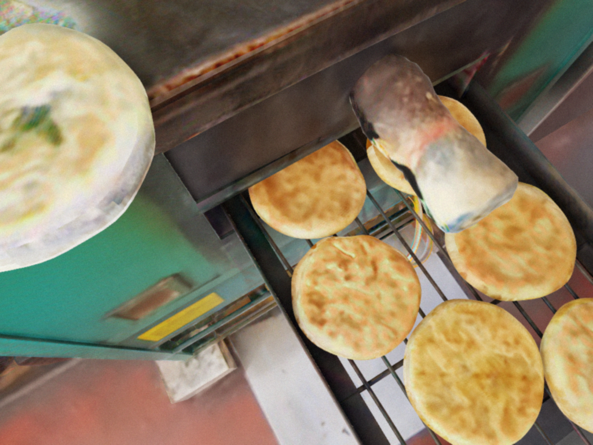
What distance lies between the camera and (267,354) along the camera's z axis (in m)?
1.022

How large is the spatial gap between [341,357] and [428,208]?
81.7 centimetres

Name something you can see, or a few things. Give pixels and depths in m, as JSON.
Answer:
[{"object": "golden pie", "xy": [481, 356], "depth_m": 0.347}, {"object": "black oven rack", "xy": [362, 426], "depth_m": 0.354}]

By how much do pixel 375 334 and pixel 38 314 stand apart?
288mm

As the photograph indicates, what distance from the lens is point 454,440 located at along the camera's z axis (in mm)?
328

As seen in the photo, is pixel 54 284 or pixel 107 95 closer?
pixel 107 95

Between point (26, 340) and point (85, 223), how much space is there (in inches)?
10.43

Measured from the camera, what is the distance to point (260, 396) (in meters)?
0.989

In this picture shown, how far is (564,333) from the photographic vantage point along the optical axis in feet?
1.146

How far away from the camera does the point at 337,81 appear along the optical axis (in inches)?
11.32

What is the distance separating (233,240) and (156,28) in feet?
0.813

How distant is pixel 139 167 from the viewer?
0.179 metres

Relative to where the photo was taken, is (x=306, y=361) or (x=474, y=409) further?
(x=306, y=361)

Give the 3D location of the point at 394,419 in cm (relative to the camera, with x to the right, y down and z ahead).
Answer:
(23.6, 47.4, 96.7)

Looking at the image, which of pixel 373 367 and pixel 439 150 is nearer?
pixel 439 150

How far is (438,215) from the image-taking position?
27.3 centimetres

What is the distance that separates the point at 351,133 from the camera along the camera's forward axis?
0.451 m

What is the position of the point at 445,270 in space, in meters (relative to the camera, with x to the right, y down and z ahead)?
(0.401, 0.129, 1.086)
